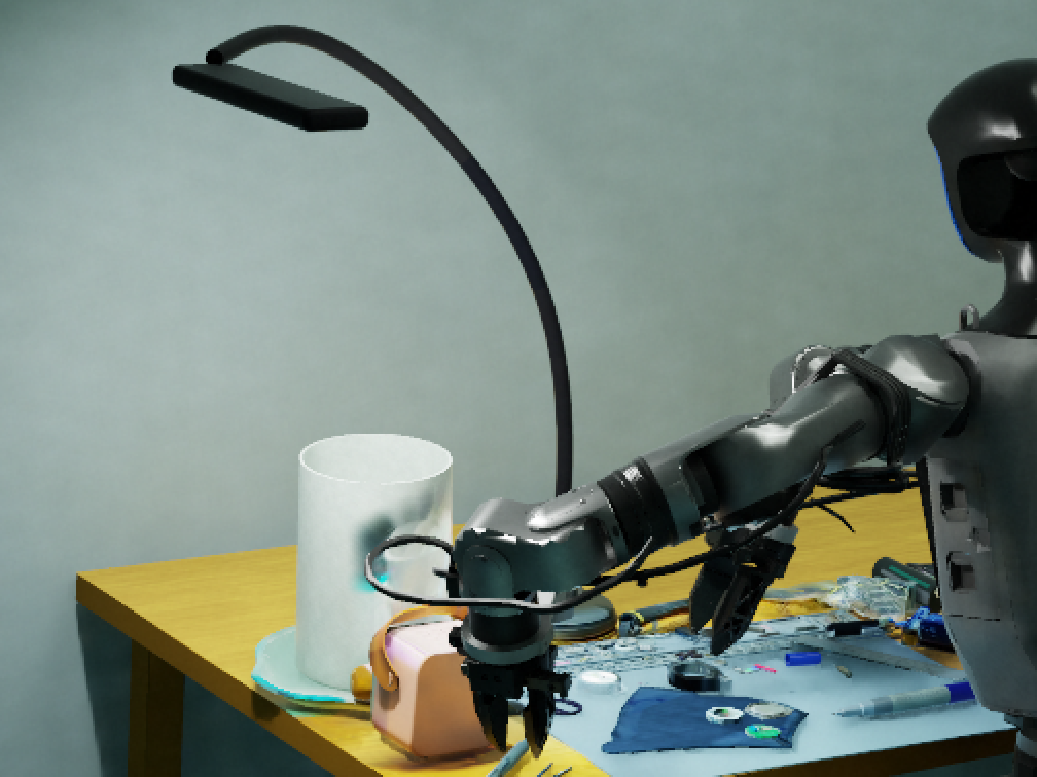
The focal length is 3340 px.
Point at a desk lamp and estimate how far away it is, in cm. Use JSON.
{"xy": [317, 114], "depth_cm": 220.4}
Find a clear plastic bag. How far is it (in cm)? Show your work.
Position in the image: (871, 599)
Endpoints: (825, 593), (915, 601)
Apparent size = √((915 - 825)² + (601 - 593)²) = 90 px
Real size ≈ 8.0 cm
Distance from the camera = focal length · real size / apparent size = 3340 · 8.0 / 90 = 296.9 cm
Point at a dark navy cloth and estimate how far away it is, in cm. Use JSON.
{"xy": [649, 714], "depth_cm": 256.2}
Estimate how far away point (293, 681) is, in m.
2.584
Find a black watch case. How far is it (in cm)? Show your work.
Position in the image: (688, 673)
Endpoints: (666, 676), (719, 676)
Apparent size = 719 - 666 = 53 px
Real size ≈ 4.2 cm
Distance from the camera = focal length · real size / apparent size = 3340 · 4.2 / 53 = 264.7 cm
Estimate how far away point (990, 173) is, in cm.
253.2
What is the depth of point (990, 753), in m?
2.607
